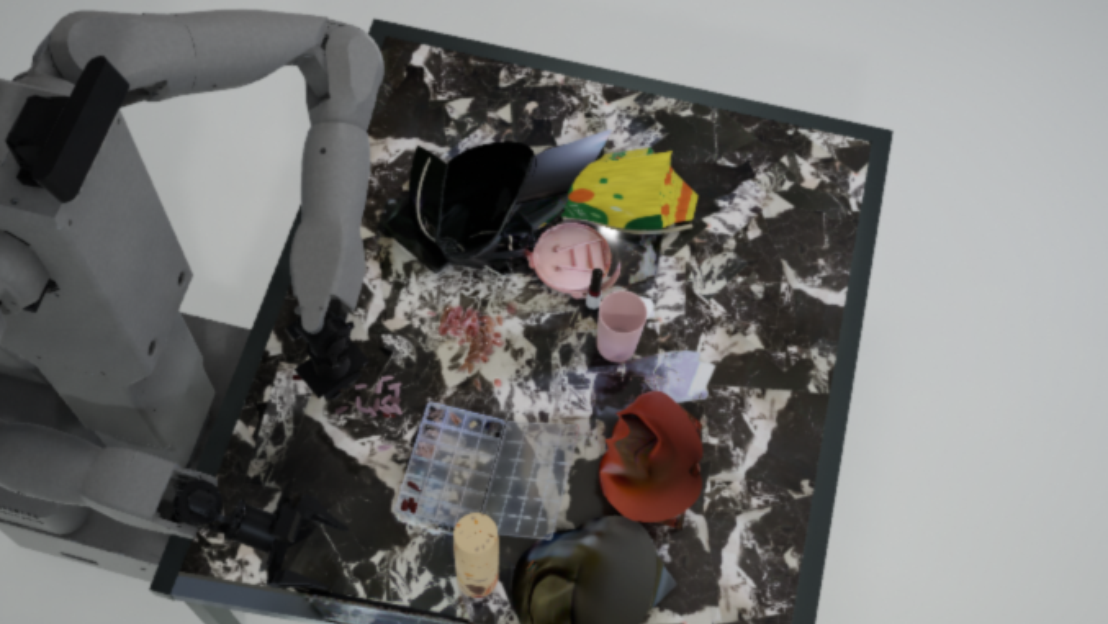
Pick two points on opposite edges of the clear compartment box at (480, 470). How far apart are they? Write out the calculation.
Actual size ≈ 26.9 cm
Edges: (410, 459), (566, 484)
Size in pixels = √((566 - 410)² + (484 - 459)²) = 158 px
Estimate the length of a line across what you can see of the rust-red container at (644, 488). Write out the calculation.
Actual size ≈ 14.9 cm
Edges: (608, 448), (698, 466)
Size in pixels = √((698 - 608)² + (466 - 448)²) = 92 px
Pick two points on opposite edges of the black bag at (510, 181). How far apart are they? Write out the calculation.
Actual size ≈ 22.1 cm
Edges: (507, 140), (518, 258)
Size in pixels = √((518 - 507)² + (258 - 140)²) = 119 px
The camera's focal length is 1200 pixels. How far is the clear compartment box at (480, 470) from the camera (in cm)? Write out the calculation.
Depth = focal length × actual size / size in pixels = 1200 × 26.9 / 158 = 204.3 cm
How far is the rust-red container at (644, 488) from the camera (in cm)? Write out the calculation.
Depth = focal length × actual size / size in pixels = 1200 × 14.9 / 92 = 194.3 cm
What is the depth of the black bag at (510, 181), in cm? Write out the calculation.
Depth = focal length × actual size / size in pixels = 1200 × 22.1 / 119 = 222.9 cm
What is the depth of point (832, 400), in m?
2.05
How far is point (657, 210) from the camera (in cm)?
215.7
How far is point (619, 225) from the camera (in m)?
2.17
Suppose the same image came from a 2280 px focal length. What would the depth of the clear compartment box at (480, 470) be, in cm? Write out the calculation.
Depth = focal length × actual size / size in pixels = 2280 × 26.9 / 158 = 388.2 cm
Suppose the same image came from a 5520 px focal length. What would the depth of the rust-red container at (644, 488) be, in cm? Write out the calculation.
Depth = focal length × actual size / size in pixels = 5520 × 14.9 / 92 = 894.0 cm
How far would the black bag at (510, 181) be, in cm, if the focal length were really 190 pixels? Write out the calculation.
Depth = focal length × actual size / size in pixels = 190 × 22.1 / 119 = 35.3 cm
